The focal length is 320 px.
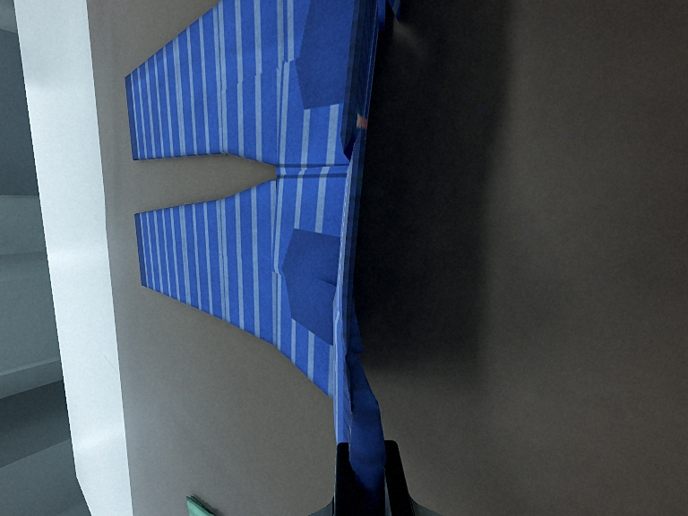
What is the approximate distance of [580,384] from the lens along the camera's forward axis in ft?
0.454

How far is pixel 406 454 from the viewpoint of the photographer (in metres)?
0.203

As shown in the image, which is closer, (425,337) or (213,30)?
(425,337)

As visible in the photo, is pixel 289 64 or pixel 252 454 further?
pixel 252 454

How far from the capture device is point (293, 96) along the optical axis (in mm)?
224

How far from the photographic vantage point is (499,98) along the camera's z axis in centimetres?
14.6

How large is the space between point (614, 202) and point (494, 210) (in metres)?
0.044

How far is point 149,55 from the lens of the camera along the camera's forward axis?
0.384 meters

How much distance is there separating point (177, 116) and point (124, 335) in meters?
0.450

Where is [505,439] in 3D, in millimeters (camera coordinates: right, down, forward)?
(82, 92, 162)

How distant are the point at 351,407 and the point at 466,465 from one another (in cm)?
11.2

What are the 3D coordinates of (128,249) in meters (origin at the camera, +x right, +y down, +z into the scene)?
(-0.353, -0.014, 0.520)

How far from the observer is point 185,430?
17.62 inches

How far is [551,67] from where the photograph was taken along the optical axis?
13.2 cm

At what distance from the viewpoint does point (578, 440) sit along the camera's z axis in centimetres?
14.1

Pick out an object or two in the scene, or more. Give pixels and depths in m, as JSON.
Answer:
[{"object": "trousers", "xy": [288, 241], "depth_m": 0.239}]

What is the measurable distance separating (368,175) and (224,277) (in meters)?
0.194
